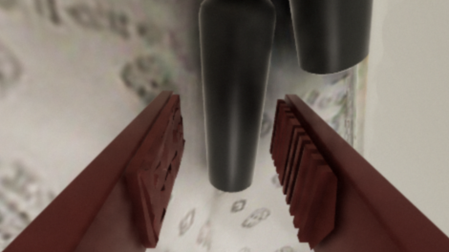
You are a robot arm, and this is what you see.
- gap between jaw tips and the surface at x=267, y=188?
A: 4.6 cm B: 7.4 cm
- B
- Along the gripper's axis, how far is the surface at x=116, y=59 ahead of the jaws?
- 1.0 cm
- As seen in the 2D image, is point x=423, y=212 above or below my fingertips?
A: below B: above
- A
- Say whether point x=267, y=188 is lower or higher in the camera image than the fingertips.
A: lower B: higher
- A
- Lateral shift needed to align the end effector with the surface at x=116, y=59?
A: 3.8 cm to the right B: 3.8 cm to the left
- B
